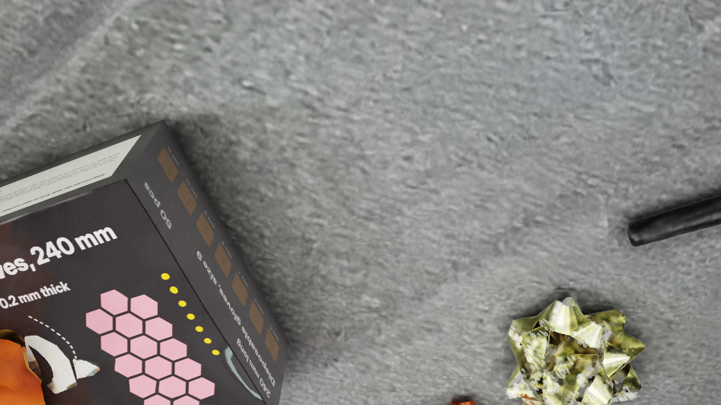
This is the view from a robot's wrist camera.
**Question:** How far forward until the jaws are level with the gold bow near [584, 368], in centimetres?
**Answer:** Around 16.6 centimeters.

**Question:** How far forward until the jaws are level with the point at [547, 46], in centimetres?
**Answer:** Around 21.5 centimeters.

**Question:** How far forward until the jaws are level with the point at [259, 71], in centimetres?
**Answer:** Around 21.6 centimeters.

